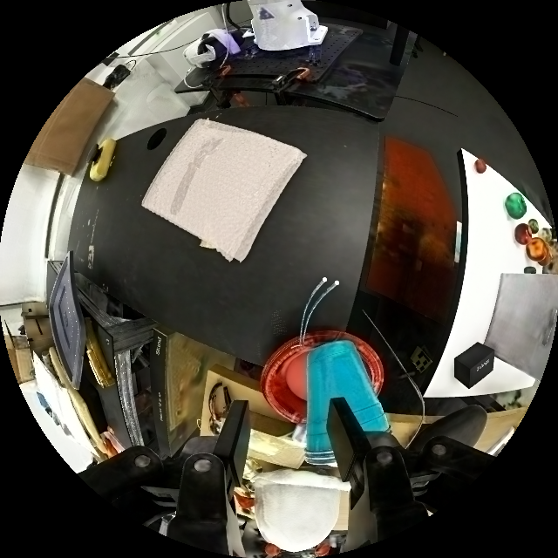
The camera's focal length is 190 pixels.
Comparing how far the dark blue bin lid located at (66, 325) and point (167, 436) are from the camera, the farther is point (167, 436).
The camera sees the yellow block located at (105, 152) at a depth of 35.1 centimetres.
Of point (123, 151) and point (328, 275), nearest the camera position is point (328, 275).
